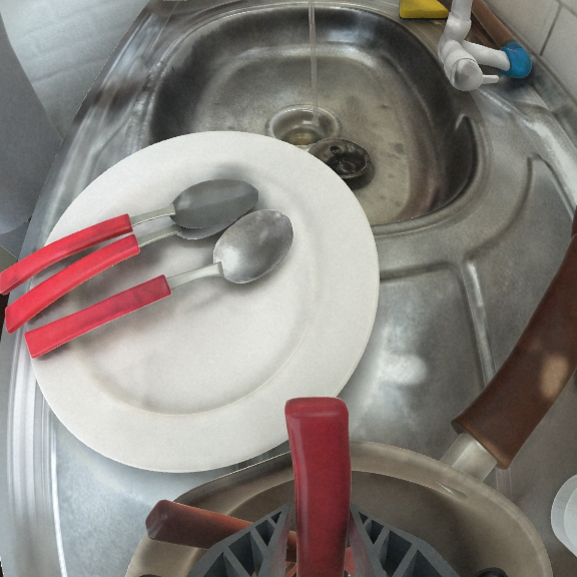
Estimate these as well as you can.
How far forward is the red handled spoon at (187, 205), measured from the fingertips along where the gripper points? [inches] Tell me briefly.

Estimated 5.0 inches.

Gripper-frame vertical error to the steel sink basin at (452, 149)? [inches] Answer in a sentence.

The gripper's vertical error to the steel sink basin at (452, 149), expressed in its own frame, is 8.7 inches up.

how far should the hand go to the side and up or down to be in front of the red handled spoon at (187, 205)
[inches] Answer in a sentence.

That's 3.5 inches to the left and 5.2 inches up.

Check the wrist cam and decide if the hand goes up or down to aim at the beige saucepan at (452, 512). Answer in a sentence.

Camera frame says down.

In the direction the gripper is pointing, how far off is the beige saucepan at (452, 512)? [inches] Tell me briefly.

Around 2.1 inches forward.

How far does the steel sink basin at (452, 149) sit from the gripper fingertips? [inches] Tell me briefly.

About 13.9 inches from the steel sink basin at (452, 149).

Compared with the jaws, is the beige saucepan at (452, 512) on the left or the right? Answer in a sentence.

Pretty sure it's right.

